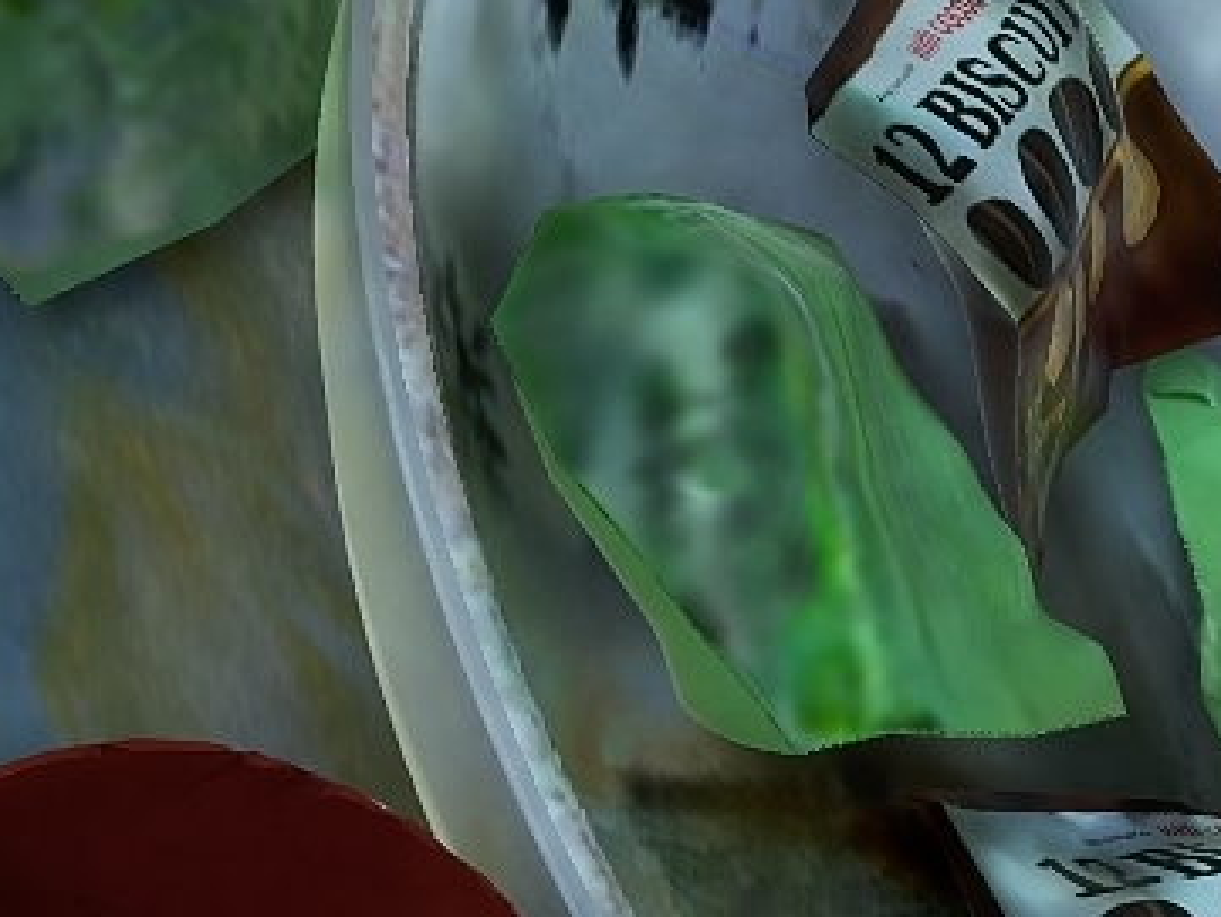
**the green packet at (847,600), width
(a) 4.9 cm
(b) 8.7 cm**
b

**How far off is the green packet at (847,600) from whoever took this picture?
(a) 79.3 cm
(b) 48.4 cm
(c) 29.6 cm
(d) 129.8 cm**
b

